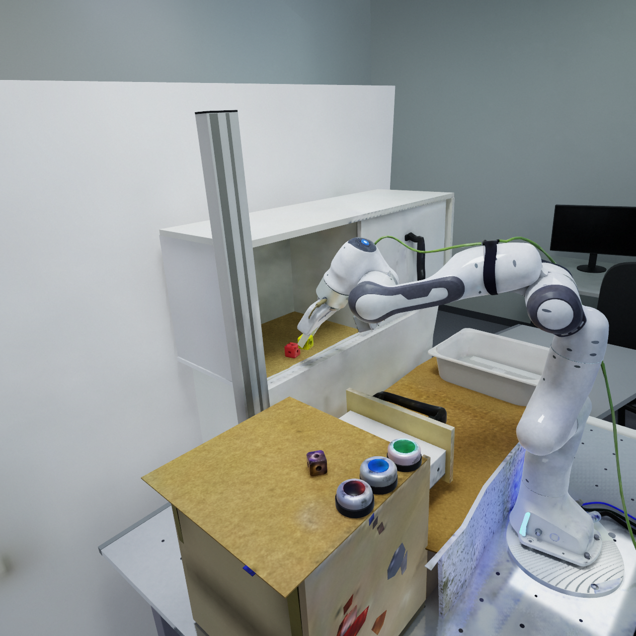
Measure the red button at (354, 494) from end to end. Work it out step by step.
Actual size: about 7.0 cm
Edges: (354, 478), (354, 518)
Size in pixels = 518 - 478 = 40 px
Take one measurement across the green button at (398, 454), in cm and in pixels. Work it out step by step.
Actual size: about 6.9 cm
Edges: (386, 454), (421, 454)
Size in pixels = 421 - 386 = 35 px
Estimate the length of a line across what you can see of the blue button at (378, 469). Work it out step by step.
Actual size: about 7.4 cm
Edges: (378, 456), (378, 494)
Size in pixels = 494 - 456 = 38 px
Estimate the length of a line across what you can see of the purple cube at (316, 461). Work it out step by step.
Actual size: about 4.7 cm
Edges: (314, 451), (319, 475)
Size in pixels = sqrt((319 - 314)^2 + (475 - 451)^2) = 25 px
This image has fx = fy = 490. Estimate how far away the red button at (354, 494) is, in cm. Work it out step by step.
Depth = focal length * actual size / size in pixels = 490 * 7.0 / 40 = 85.8 cm
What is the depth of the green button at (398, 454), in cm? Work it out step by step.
Depth = focal length * actual size / size in pixels = 490 * 6.9 / 35 = 96.6 cm
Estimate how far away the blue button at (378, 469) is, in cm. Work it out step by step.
Depth = focal length * actual size / size in pixels = 490 * 7.4 / 38 = 95.4 cm
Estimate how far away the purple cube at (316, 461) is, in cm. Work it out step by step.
Depth = focal length * actual size / size in pixels = 490 * 4.7 / 25 = 92.1 cm
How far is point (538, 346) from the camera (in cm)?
177.2
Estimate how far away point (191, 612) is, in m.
1.186
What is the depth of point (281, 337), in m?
1.607
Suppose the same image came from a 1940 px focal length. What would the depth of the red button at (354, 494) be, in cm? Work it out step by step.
Depth = focal length * actual size / size in pixels = 1940 * 7.0 / 40 = 339.5 cm
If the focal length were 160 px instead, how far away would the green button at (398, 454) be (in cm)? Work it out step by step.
Depth = focal length * actual size / size in pixels = 160 * 6.9 / 35 = 31.5 cm
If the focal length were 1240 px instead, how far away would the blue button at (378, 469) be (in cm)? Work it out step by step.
Depth = focal length * actual size / size in pixels = 1240 * 7.4 / 38 = 241.5 cm
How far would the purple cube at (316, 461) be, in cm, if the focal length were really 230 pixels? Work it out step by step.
Depth = focal length * actual size / size in pixels = 230 * 4.7 / 25 = 43.2 cm
